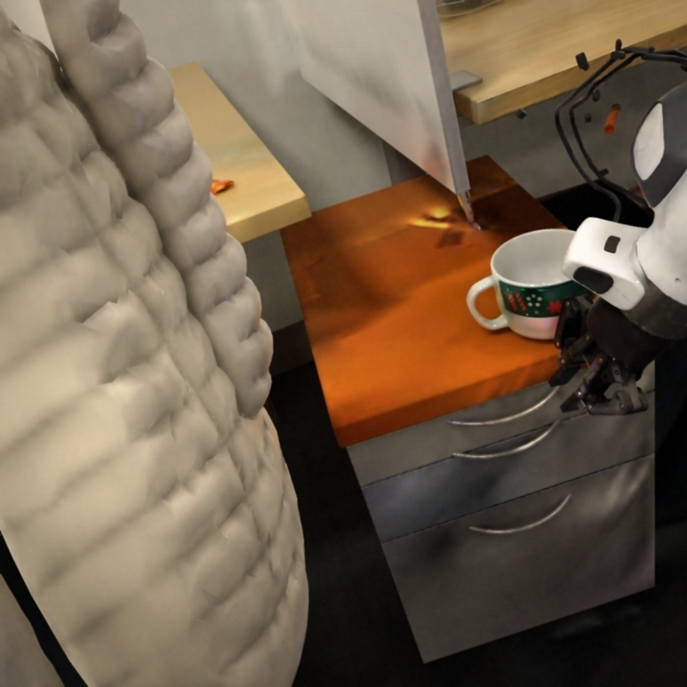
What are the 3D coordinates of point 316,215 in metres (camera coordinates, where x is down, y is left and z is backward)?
(-0.224, 0.046, -1.255)

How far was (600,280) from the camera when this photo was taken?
0.60 m

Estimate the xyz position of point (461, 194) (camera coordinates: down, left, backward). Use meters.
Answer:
(-0.222, -0.176, -1.067)

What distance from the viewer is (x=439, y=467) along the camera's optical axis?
2.913ft

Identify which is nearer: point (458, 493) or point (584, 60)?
point (584, 60)

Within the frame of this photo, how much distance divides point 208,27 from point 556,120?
0.97 meters

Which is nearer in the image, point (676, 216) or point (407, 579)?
point (676, 216)

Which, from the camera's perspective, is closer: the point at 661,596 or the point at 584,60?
the point at 584,60

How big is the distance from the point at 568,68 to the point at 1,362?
701 millimetres

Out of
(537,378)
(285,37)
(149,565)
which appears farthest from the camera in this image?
(285,37)

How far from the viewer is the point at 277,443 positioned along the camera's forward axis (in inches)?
23.54

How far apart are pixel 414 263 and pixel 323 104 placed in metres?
0.69

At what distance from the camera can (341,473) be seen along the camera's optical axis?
1553 mm

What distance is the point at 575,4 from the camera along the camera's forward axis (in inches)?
39.62

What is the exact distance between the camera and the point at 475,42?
98.4cm

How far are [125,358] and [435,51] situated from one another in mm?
533

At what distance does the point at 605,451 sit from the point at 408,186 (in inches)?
22.50

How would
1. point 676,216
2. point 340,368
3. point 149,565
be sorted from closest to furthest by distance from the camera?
point 149,565
point 676,216
point 340,368

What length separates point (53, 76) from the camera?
1.298ft

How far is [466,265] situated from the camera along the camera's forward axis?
100.6 cm

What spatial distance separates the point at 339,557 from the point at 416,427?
2.065ft

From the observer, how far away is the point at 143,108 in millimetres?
415

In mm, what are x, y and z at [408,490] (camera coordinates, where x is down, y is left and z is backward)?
(185, -82, -900)
